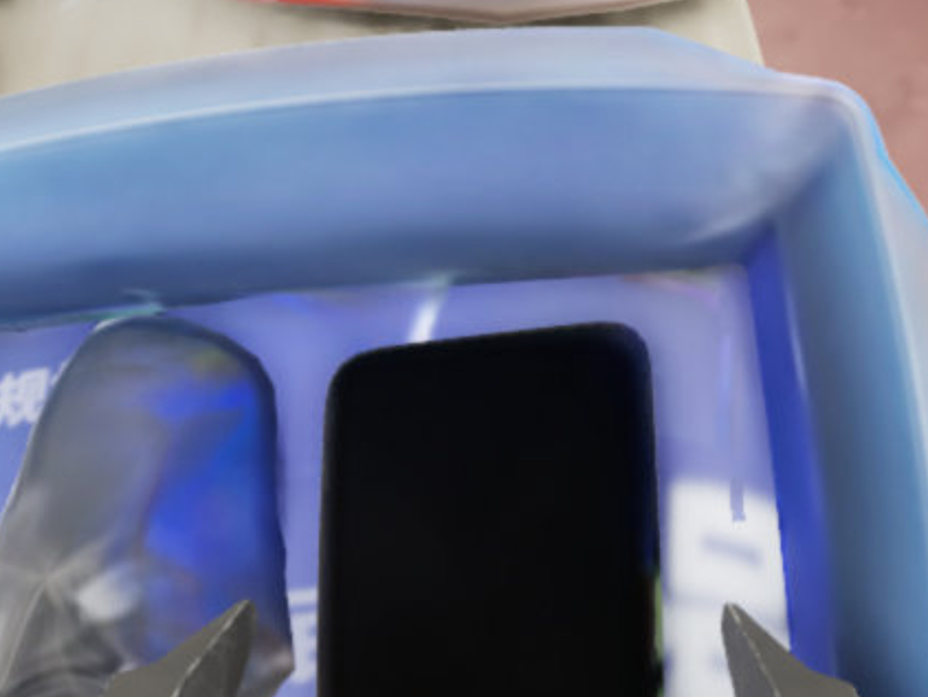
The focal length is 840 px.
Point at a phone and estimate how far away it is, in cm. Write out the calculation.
Location: (478, 555)
Edges: (317, 656), (663, 648)
Apparent size = sqrt((663 - 317)**2 + (656 - 648)**2) = 346 px
Actual size ~ 7.7 cm
Distance = focal length * actual size / apparent size = 840 * 7.7 / 346 = 18.7 cm
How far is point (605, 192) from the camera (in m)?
0.167
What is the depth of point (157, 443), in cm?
17.0
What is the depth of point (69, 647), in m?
0.158
